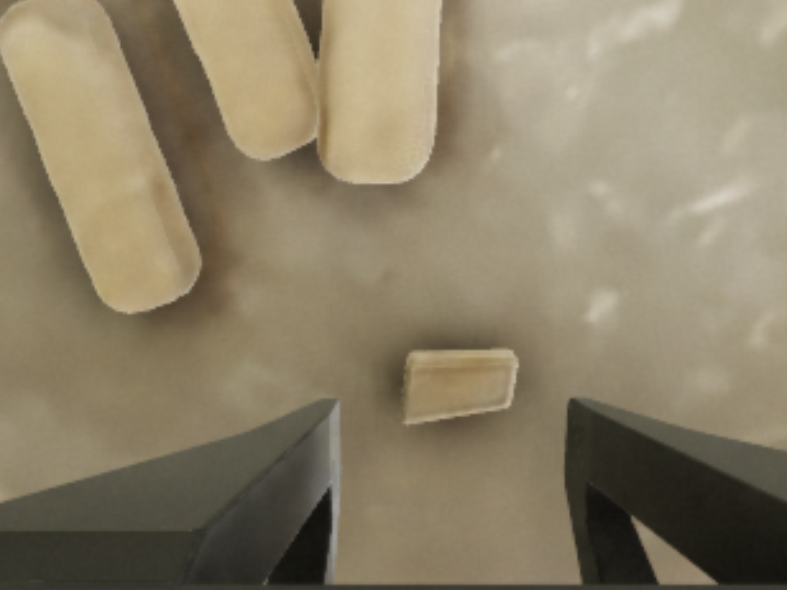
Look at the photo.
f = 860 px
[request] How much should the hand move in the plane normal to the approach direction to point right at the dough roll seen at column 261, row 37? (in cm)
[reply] 3.1 centimetres left, 5.8 centimetres up
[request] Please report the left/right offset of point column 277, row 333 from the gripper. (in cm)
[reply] 3.1 centimetres left
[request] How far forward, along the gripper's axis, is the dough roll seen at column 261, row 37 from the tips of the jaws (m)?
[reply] 0.026 metres
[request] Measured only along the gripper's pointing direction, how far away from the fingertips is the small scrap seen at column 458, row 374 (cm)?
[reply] 2.0 centimetres
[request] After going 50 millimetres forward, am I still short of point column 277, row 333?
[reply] no
